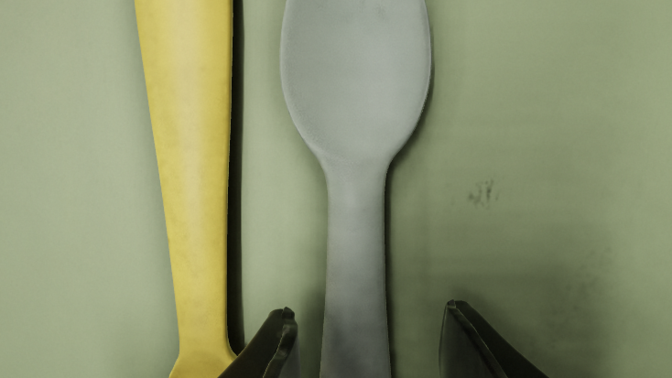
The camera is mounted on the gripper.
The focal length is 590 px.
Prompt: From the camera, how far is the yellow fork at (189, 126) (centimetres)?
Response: approx. 13 cm

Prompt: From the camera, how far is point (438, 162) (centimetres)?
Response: approx. 14 cm

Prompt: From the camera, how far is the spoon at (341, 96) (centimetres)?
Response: approx. 13 cm

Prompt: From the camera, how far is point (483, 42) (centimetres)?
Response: approx. 13 cm

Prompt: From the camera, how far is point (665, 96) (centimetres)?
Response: approx. 14 cm

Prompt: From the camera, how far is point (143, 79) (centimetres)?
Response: approx. 14 cm

